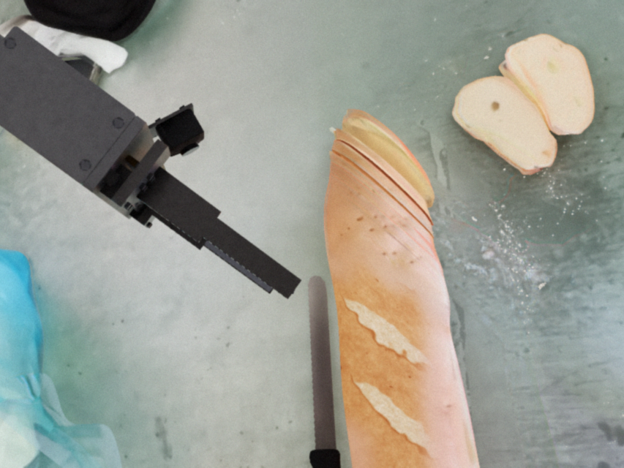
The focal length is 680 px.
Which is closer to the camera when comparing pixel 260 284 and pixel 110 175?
pixel 110 175

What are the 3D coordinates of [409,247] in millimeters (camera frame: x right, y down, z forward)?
(89, 12, 625)

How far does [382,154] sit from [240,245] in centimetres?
37.0

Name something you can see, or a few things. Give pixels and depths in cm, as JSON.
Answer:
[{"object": "long bread loaf", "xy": [394, 428], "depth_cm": 54.9}, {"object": "black handled bread knife", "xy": [321, 360], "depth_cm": 65.8}]

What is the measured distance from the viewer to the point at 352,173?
0.661 m

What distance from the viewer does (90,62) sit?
3.063ft

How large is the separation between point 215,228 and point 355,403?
10.96 inches

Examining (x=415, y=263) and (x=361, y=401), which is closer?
(x=361, y=401)

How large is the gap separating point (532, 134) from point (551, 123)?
0.066ft

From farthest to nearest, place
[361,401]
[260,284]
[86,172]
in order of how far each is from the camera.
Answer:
[361,401] → [260,284] → [86,172]

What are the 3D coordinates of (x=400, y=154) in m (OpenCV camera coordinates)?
(0.087, -0.078, 0.671)

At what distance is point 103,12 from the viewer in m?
0.916

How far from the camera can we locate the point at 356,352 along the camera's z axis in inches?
23.13

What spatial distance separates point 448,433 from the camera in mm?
552

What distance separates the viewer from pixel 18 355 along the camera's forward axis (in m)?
0.727

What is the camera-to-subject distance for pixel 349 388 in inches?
22.89

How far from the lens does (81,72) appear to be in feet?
3.112

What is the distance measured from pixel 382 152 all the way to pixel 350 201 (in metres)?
0.076
